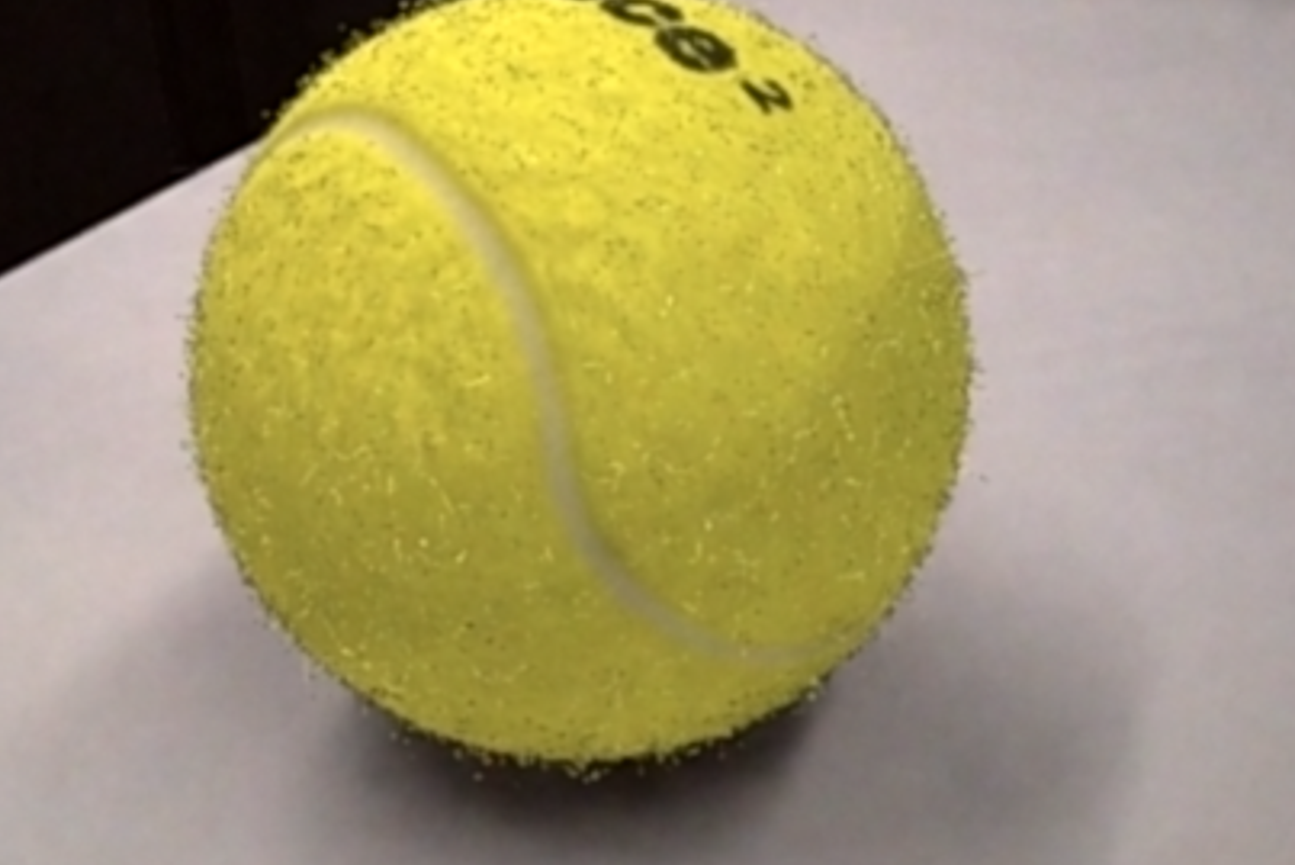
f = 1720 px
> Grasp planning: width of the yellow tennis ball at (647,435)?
about 6.1 cm
